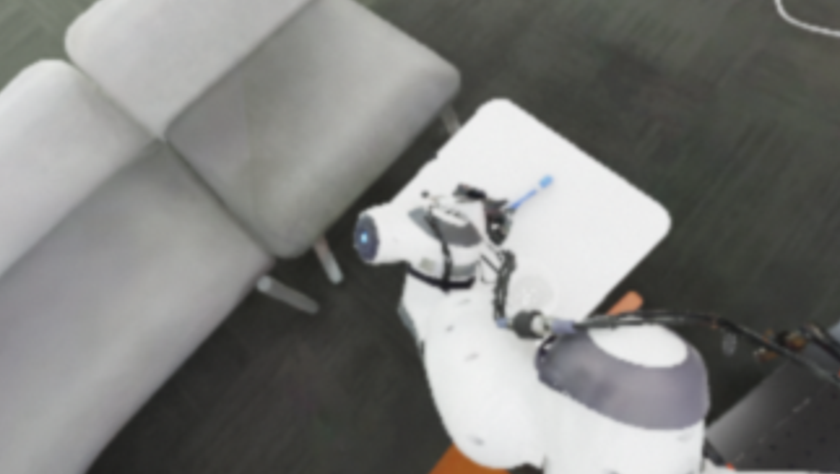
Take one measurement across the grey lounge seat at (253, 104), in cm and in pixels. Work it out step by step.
True span: about 65.8 cm
Endpoints: (192, 166), (356, 2)
Span in the image = sqrt((356 - 192)^2 + (166 - 2)^2) = 232 px
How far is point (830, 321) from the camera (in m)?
1.404
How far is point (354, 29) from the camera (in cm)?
163.0
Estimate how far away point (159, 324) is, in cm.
139.2
